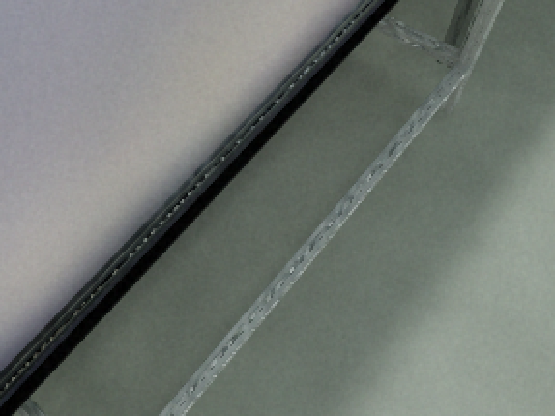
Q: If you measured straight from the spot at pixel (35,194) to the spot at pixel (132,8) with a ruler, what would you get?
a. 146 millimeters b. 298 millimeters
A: a
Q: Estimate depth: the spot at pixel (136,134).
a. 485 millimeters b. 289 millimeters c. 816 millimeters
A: a
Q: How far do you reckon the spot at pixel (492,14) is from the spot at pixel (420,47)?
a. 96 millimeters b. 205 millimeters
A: b
